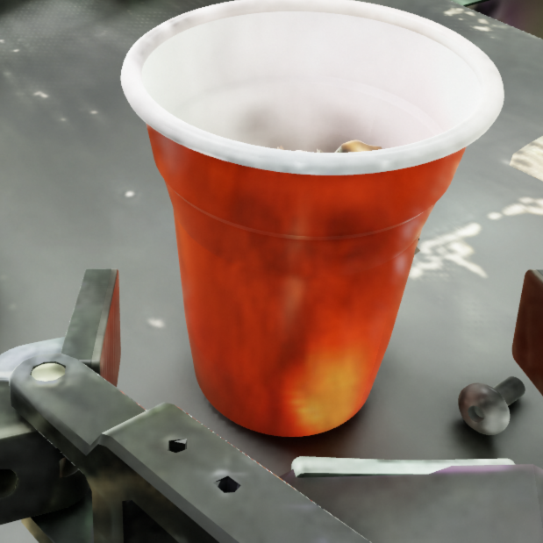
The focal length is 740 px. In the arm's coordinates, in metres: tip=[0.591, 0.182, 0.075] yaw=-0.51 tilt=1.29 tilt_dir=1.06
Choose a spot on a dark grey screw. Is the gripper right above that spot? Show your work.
Dark grey screw: pixel (480, 400)
Where the gripper would land: (295, 416)
Offset right in the image ≈ 0.048 m
Offset up in the image ≈ 0.000 m
Image right, in the arm's axes = (cos(yaw), sin(yaw)) = (cos(-0.51), sin(-0.51)) = (0.873, -0.488)
Image up, in the arm's axes = (-sin(yaw), cos(yaw)) = (0.488, 0.873)
Move = offset right × image right + offset up × image up = 0.048 × (0.873, -0.488) + 0.000 × (0.488, 0.873) = (0.042, -0.023) m
Goal = tip + move = (0.591, 0.182) + (0.042, -0.023) = (0.633, 0.159) m
Distance to move = √(0.042² + (-0.023)²) = 0.048 m
Lined up (within 0.02 m)? 0.048 ≥ 0.02, so no
